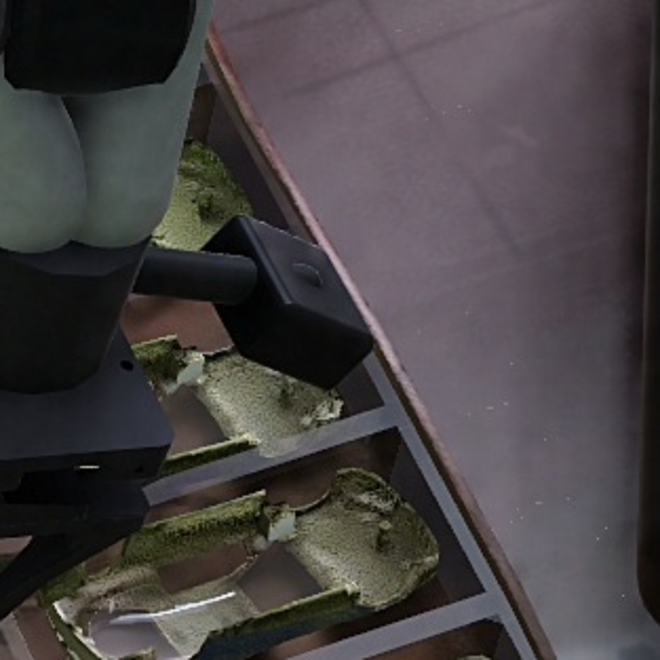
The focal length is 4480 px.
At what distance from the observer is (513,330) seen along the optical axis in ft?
5.789

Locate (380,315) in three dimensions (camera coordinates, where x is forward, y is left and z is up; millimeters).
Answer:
(1769, -20, 6)

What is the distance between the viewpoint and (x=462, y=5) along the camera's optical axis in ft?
6.170

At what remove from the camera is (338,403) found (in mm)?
1444

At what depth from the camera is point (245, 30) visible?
6.138 feet

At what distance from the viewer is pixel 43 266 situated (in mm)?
1196

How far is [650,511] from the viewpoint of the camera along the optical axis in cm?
157.6

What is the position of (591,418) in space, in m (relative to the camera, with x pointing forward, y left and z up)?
(1.735, -0.101, -0.034)

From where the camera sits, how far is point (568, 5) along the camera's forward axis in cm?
188.1

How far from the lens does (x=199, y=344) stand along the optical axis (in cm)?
147.9

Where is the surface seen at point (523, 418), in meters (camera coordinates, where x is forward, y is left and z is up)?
(1.735, -0.075, -0.034)

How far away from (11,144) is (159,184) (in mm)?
46

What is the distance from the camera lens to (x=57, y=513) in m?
1.231
